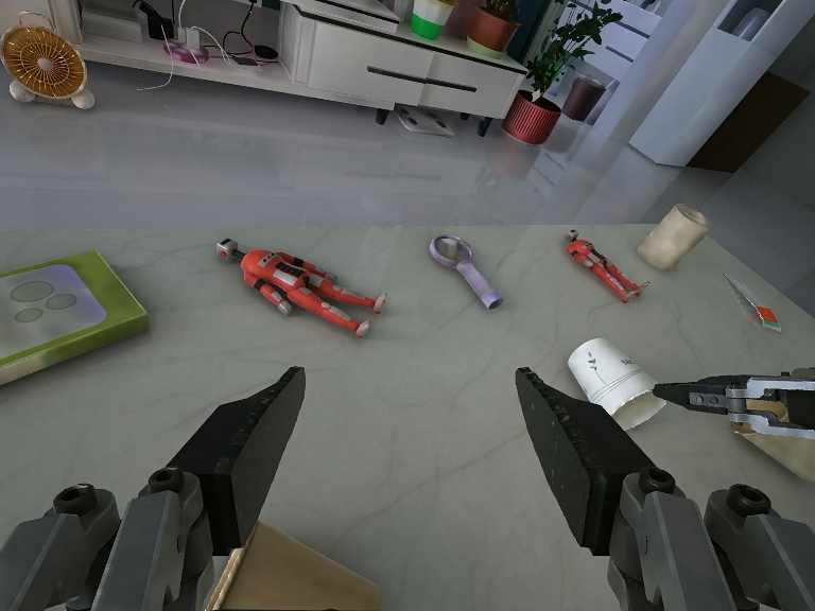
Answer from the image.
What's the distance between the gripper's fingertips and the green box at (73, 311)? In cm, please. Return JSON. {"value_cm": 31.2}
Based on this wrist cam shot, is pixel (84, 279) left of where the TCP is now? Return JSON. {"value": true}
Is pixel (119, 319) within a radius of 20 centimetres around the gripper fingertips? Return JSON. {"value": false}
